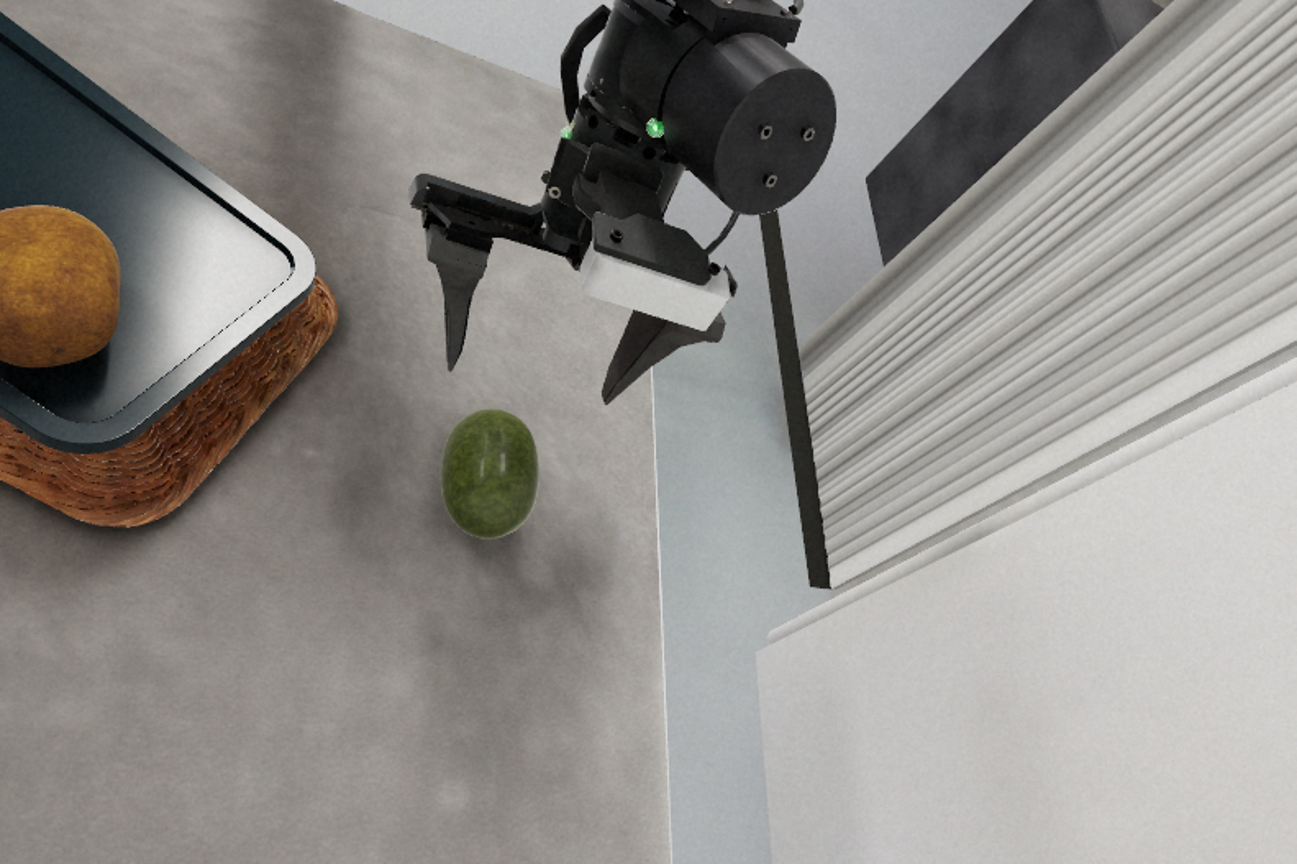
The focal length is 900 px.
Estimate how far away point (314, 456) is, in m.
0.519
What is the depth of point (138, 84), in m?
0.563
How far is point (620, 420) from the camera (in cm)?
64.4
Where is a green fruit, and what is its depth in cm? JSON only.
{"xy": [484, 461], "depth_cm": 51.0}
